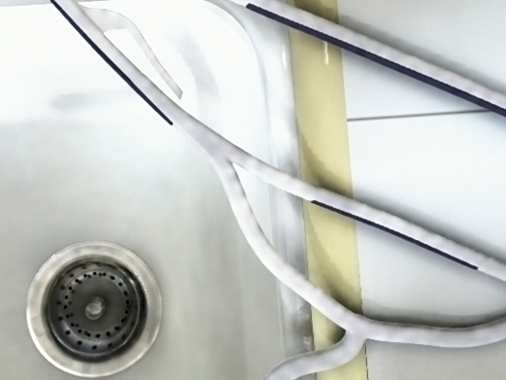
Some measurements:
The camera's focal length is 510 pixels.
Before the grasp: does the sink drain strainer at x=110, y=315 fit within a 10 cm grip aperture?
yes
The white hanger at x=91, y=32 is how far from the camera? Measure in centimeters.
roughly 24.5 cm
